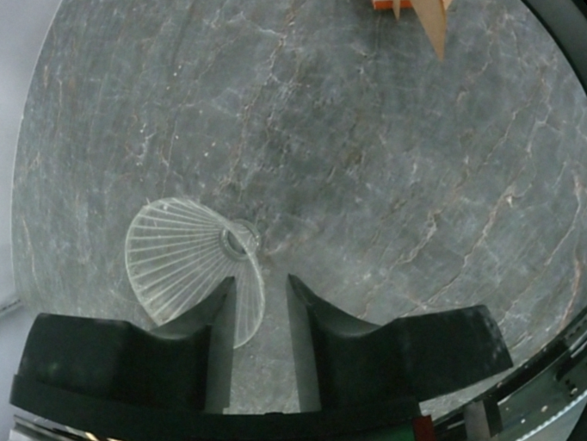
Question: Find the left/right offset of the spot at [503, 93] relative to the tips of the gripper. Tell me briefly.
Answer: Around 16.4 centimeters to the right.

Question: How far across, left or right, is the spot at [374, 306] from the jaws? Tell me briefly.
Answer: For the spot at [374, 306]: 8.8 centimeters to the right.

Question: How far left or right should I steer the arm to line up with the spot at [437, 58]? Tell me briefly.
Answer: I'd say 11.8 centimeters to the right.

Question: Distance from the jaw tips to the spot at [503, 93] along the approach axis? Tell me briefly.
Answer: The spot at [503, 93]: 6.3 centimeters.

